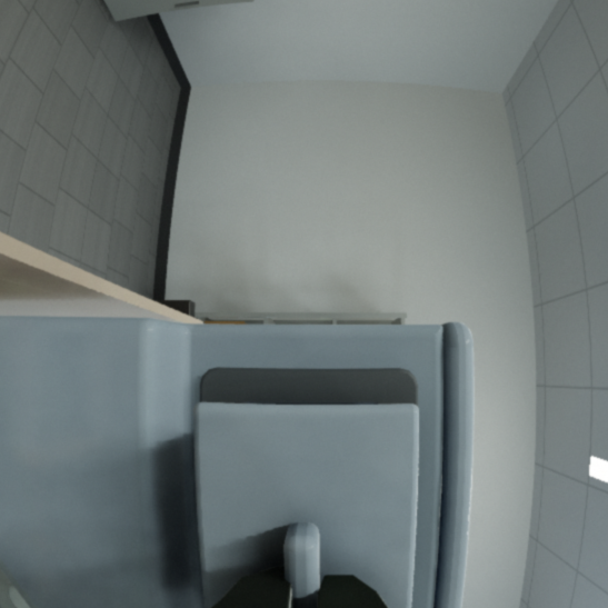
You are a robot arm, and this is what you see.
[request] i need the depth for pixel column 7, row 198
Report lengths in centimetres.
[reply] It's 141.6 centimetres away.
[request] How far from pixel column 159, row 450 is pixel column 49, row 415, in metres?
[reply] That's roughly 0.039 metres.
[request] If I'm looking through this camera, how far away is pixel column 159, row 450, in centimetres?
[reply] The camera is 11.7 centimetres from pixel column 159, row 450.
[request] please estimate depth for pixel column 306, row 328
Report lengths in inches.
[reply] Roughly 5.3 inches.
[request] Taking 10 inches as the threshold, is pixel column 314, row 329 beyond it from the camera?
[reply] Nope.
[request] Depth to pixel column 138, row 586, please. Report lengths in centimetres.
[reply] 10.6 centimetres, roughly.
